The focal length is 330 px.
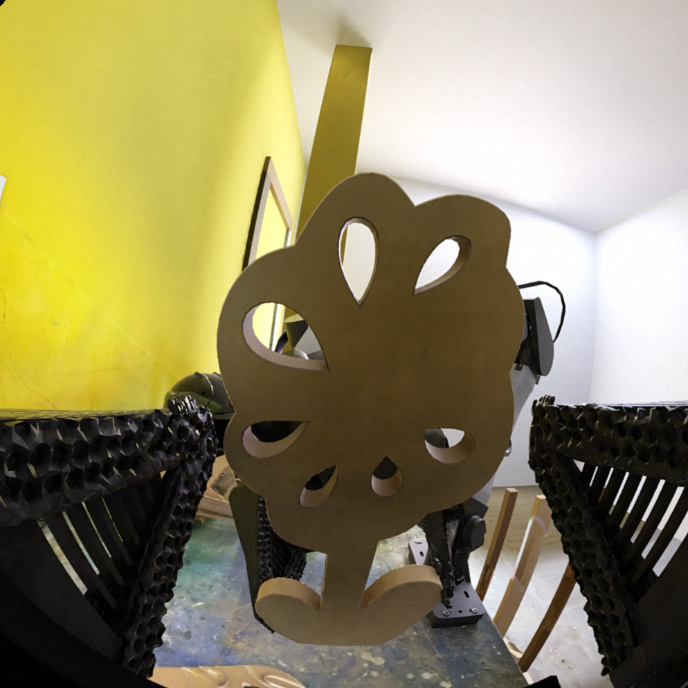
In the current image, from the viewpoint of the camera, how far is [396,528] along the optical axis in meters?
0.090

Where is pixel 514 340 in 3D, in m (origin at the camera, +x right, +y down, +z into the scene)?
(0.043, -0.001, 0.076)

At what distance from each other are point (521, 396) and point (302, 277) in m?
0.437

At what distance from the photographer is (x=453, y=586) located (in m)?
0.104

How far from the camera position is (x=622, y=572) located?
0.041m

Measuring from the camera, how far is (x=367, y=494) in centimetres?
8.7

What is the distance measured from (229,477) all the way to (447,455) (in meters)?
0.528

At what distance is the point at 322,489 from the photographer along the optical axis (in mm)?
95

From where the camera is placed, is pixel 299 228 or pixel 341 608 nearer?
pixel 341 608

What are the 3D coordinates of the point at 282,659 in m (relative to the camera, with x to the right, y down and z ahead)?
(-0.067, 0.336, 0.236)

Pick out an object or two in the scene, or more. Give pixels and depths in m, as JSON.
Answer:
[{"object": "tan wooden flower cutout", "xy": [435, 367], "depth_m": 0.078}]

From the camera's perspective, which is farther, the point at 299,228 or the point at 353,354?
the point at 299,228

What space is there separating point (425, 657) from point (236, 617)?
8.91 inches

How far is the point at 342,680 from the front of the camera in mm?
216

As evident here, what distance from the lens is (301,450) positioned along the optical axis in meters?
0.084

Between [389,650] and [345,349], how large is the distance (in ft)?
1.308

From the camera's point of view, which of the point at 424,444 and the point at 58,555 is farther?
the point at 58,555

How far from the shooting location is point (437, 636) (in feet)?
0.936
